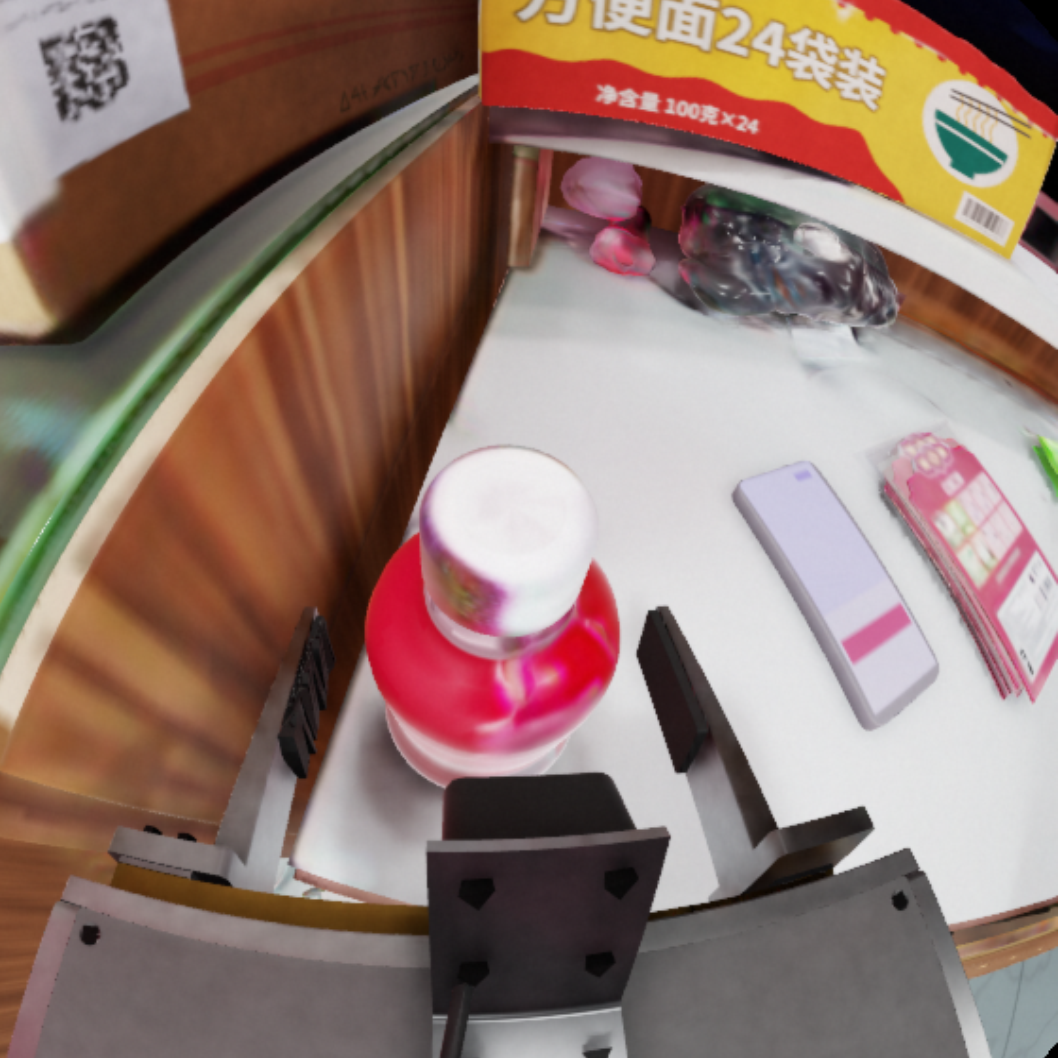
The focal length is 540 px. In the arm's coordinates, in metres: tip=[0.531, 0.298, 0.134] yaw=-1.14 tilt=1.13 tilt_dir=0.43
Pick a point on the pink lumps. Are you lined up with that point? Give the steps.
Pink lumps: at (628, 238)
Where the gripper would land if lowered straight down: (479, 697)
Error right in the image ~ 0.134 m
Error up in the image ~ 0.356 m
Image right, in the arm's axes = (cos(yaw), sin(yaw)) = (cos(-1.14), sin(-1.14)) = (0.418, -0.909)
Image up, in the arm's axes = (-sin(yaw), cos(yaw)) = (0.909, 0.418)
Move = error right * image right + error up * image up = 0.134 * (0.418, -0.909) + 0.356 * (0.909, 0.418) = (0.380, 0.027) m
Goal = tip + move = (0.531, 0.298) + (0.380, 0.027) = (0.911, 0.325) m
Distance to move = sqrt(0.380**2 + 0.027**2) = 0.381 m
Lined up (within 0.02 m)? 0.381 >= 0.02, so no
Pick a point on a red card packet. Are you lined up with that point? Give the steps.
Red card packet: at (981, 509)
Where the gripper would land if lowered straight down: (479, 697)
Error right in the image ~ 0.371 m
Error up in the image ~ 0.096 m
Image right, in the arm's axes = (cos(yaw), sin(yaw)) = (cos(-1.14), sin(-1.14)) = (0.418, -0.909)
Image up, in the arm's axes = (-sin(yaw), cos(yaw)) = (0.909, 0.418)
Move = error right * image right + error up * image up = 0.371 * (0.418, -0.909) + 0.096 * (0.909, 0.418) = (0.242, -0.297) m
Goal = tip + move = (0.531, 0.298) + (0.242, -0.297) = (0.773, 0.001) m
Distance to move = sqrt(0.242**2 + (-0.297)**2) = 0.383 m
Lined up (within 0.02 m)? 0.383 >= 0.02, so no
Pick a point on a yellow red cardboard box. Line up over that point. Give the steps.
Yellow red cardboard box: at (796, 72)
Where the gripper would land if lowered straight down: (479, 697)
Error right in the image ~ 0.195 m
Error up in the image ~ 0.279 m
Image right, in the arm's axes = (cos(yaw), sin(yaw)) = (cos(-1.14), sin(-1.14)) = (0.418, -0.909)
Image up, in the arm's axes = (-sin(yaw), cos(yaw)) = (0.909, 0.418)
Move = error right * image right + error up * image up = 0.195 * (0.418, -0.909) + 0.279 * (0.909, 0.418) = (0.335, -0.061) m
Goal = tip + move = (0.531, 0.298) + (0.335, -0.061) = (0.866, 0.237) m
Distance to move = sqrt(0.335**2 + (-0.061)**2) = 0.341 m
Lined up before the move (within 0.02 m)? 0.341 >= 0.02, so no
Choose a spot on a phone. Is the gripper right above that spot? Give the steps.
Phone: at (862, 605)
Where the gripper would land if lowered straight down: (479, 697)
Error right in the image ~ 0.207 m
Error up in the image ~ 0.032 m
Image right, in the arm's axes = (cos(yaw), sin(yaw)) = (cos(-1.14), sin(-1.14)) = (0.418, -0.909)
Image up, in the arm's axes = (-sin(yaw), cos(yaw)) = (0.909, 0.418)
Move = error right * image right + error up * image up = 0.207 * (0.418, -0.909) + 0.032 * (0.909, 0.418) = (0.116, -0.175) m
Goal = tip + move = (0.531, 0.298) + (0.116, -0.175) = (0.647, 0.123) m
Distance to move = sqrt(0.116**2 + (-0.175)**2) = 0.210 m
Lined up (within 0.02 m)? 0.210 >= 0.02, so no
